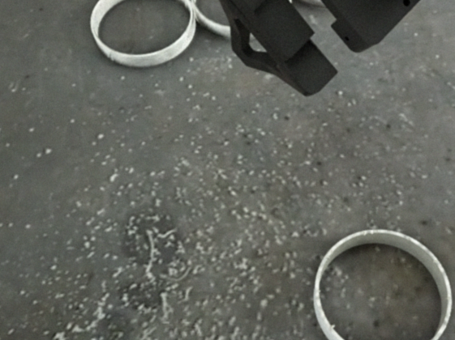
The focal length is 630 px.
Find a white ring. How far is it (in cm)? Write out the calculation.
Position in the image: (107, 0)
Edge pixels: (90, 23), (195, 23)
Apparent size = 195 - 90 = 105 px
True size: about 7.6 cm
Distance from the camera = focal length * true size / apparent size = 630 * 7.6 / 105 = 45.6 cm
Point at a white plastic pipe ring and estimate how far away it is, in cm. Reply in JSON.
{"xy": [431, 263], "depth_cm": 36.3}
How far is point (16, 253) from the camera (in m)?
0.381
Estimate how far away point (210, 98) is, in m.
0.439
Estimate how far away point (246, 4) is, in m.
0.277
